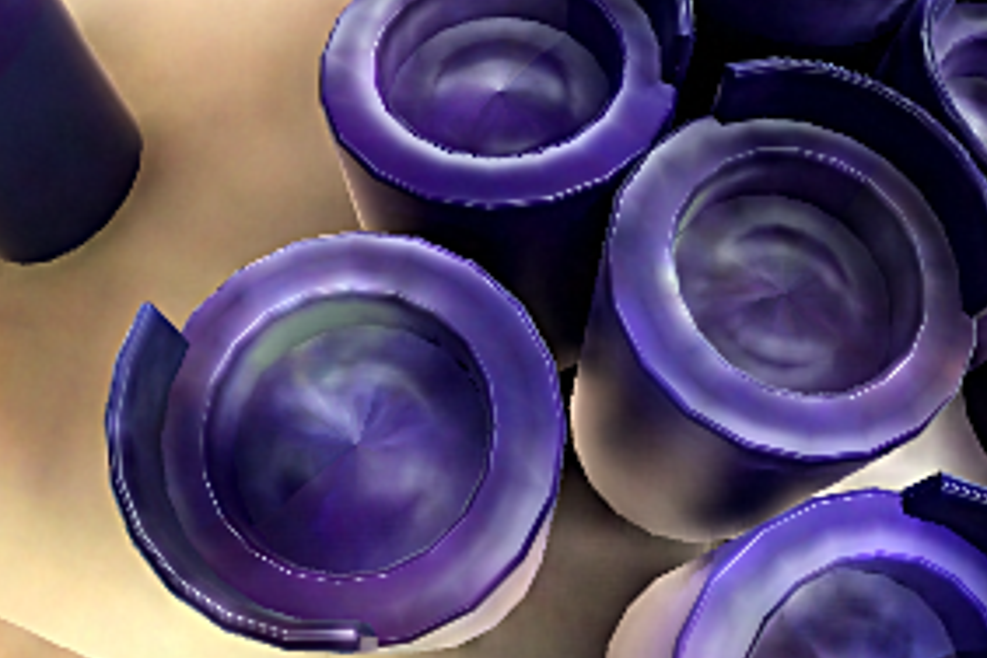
<question>I'm curious how wide the purple cylinder located at (x=873, y=281) is. Reply in plain English.</question>
<answer>I'd say 2.9 centimeters.</answer>
